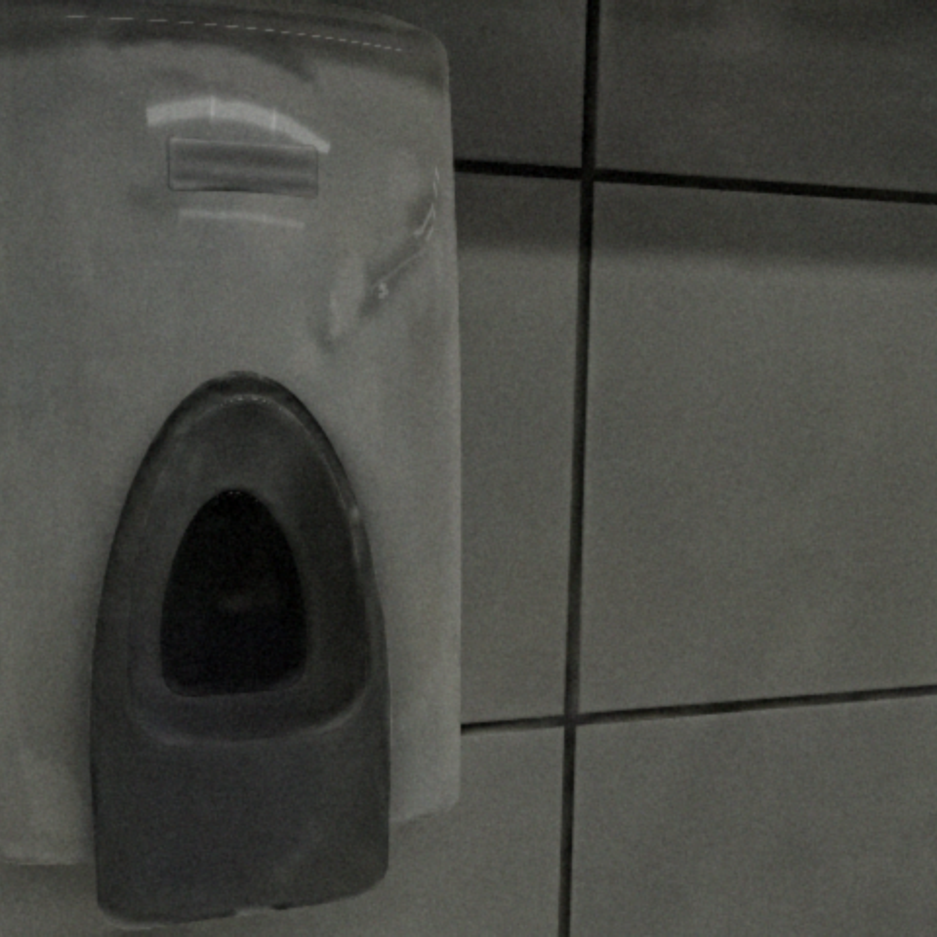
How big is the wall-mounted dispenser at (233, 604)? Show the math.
True size ~ 14.1 cm
Edge pixels: (221, 375), (250, 917)
Apparent size = sqrt((250 - 221)**2 + (917 - 375)**2) = 543 px
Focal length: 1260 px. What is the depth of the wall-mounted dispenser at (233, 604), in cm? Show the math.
Distance = focal length * true size / apparent size = 1260 * 14.1 / 543 = 32.7 cm
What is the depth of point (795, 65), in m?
0.47
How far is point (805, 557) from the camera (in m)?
0.50
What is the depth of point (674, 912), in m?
0.50
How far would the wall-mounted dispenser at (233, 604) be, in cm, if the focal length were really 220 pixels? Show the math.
Distance = focal length * true size / apparent size = 220 * 14.1 / 543 = 5.7 cm
